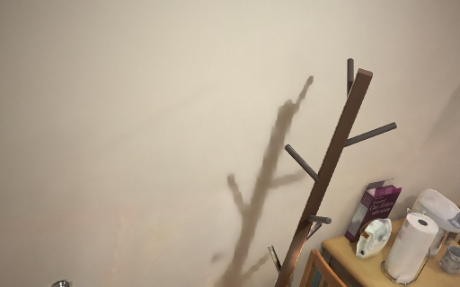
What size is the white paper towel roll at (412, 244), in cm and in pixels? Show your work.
Actual span ≈ 32.0 cm
Opposite edges: (395, 282), (426, 216)
Apparent span = √((426 − 395)² + (282 − 216)²) = 73 px
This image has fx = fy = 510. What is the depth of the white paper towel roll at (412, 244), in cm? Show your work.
Depth = focal length × actual span ÷ apparent span = 510 × 32.0 ÷ 73 = 223.6 cm
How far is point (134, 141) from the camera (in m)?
1.50
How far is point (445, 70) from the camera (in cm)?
220.8
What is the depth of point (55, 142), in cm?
136.3
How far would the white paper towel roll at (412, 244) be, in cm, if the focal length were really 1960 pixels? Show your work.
Depth = focal length × actual span ÷ apparent span = 1960 × 32.0 ÷ 73 = 859.2 cm
